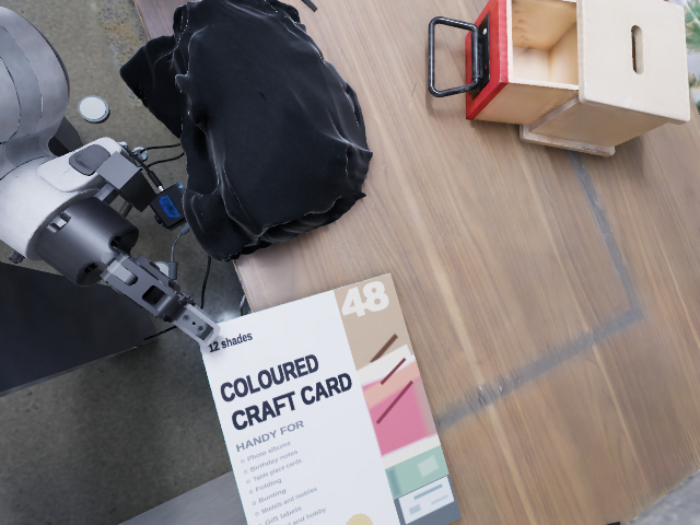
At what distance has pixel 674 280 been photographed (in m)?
0.61

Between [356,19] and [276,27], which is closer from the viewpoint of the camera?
[276,27]

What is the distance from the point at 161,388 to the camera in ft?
3.93

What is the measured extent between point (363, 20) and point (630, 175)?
43.2 cm

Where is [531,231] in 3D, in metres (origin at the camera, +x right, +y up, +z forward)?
(0.236, 0.041, 0.551)

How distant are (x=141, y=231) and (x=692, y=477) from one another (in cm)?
131.8

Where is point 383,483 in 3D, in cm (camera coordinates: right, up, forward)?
(3.5, -23.4, 44.7)

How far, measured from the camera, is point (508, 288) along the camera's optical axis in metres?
0.53

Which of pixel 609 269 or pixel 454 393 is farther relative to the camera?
pixel 609 269

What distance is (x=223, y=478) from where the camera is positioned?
1185 millimetres

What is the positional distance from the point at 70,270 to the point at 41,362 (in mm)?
187

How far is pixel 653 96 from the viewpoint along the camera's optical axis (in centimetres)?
48.2

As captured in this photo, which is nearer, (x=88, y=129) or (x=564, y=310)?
(x=564, y=310)

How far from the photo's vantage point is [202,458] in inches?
47.49

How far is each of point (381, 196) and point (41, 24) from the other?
1.33 m

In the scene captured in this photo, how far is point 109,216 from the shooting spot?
387mm

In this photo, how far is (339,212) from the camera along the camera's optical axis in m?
0.47
